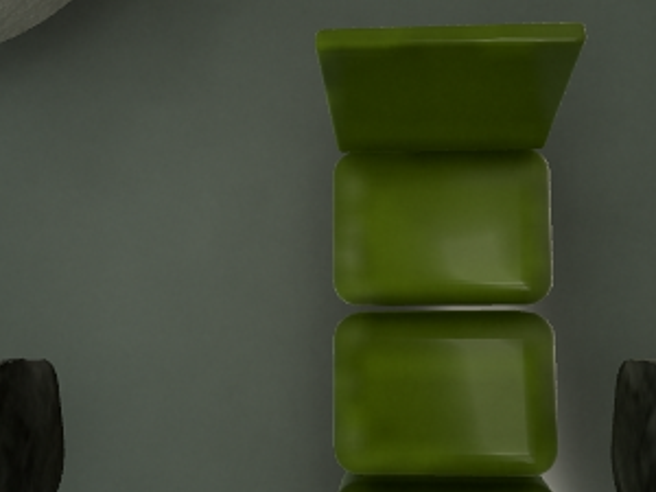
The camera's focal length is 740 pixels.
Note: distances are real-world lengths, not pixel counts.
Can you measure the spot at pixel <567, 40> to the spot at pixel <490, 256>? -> 37 mm
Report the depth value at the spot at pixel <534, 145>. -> 110 mm
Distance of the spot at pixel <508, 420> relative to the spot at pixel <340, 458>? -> 26 mm
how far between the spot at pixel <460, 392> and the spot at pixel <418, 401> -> 6 mm
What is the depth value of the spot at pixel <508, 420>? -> 109 mm
